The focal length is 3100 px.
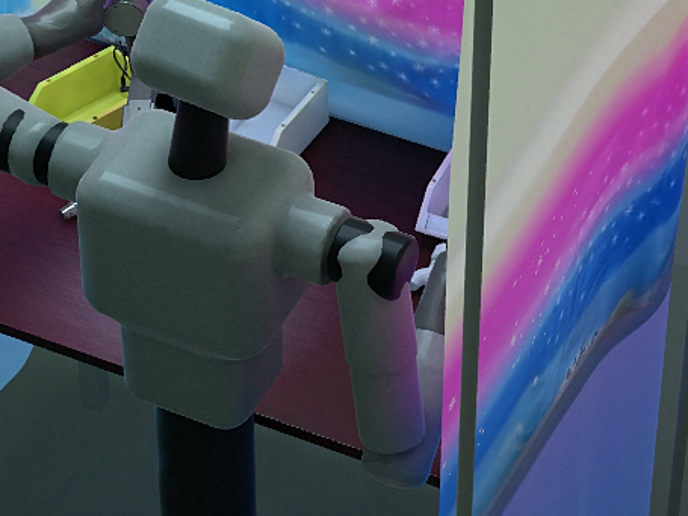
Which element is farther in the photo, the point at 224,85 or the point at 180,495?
the point at 180,495

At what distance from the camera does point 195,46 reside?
3.624 m

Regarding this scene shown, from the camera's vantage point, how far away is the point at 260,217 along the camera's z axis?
146.28 inches

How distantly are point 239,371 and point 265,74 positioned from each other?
1.370ft

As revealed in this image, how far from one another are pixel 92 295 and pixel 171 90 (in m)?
0.340

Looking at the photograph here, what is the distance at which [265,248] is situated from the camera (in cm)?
371.4

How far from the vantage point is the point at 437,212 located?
4.431 m

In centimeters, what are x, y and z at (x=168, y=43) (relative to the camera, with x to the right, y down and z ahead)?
(-20.6, -25.2, 363.8)

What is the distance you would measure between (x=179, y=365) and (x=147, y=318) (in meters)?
0.099

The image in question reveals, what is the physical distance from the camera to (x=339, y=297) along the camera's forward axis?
3.758 meters

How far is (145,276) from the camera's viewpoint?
12.420 feet

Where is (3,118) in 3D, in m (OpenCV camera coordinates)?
(-0.427, -0.174, 3.894)

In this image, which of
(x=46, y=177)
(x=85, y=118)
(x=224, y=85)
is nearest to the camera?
(x=224, y=85)

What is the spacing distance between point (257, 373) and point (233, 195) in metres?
0.303

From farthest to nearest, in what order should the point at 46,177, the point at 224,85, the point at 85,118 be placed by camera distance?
the point at 85,118 → the point at 46,177 → the point at 224,85

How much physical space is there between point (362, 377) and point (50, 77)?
0.969 meters

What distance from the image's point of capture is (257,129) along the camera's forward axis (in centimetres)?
459.1

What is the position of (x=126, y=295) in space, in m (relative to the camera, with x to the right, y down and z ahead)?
(-0.268, 0.047, 3.827)

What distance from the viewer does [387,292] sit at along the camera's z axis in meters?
3.712

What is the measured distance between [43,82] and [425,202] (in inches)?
23.89

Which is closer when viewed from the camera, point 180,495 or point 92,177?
point 92,177

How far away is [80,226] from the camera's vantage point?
3.794 meters

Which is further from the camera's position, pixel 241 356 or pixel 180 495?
pixel 180 495
